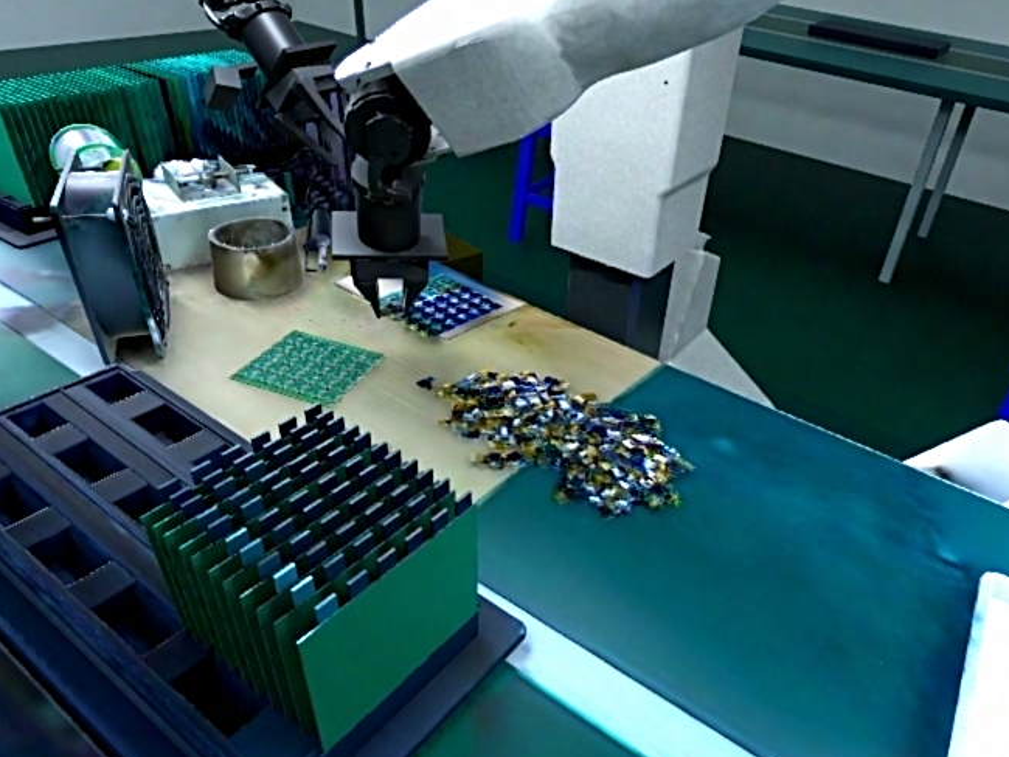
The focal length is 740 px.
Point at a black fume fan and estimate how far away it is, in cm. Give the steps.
Pixel: (138, 290)
Opposite edges: (73, 152), (125, 336)
Apparent size = sqrt((125 - 73)**2 + (336 - 152)**2) = 191 px
Physical size ~ 18.7 cm
Distance = focal length * physical size / apparent size = 740 * 18.7 / 191 = 72.5 cm
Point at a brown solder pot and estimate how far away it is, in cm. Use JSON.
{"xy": [267, 261], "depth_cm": 82.5}
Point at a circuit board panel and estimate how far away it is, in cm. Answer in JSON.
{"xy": [458, 295], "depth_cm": 88.7}
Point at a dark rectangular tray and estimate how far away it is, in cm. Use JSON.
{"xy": [72, 554], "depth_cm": 52.5}
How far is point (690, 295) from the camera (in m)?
1.287
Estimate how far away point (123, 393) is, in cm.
67.2
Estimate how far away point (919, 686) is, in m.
0.514
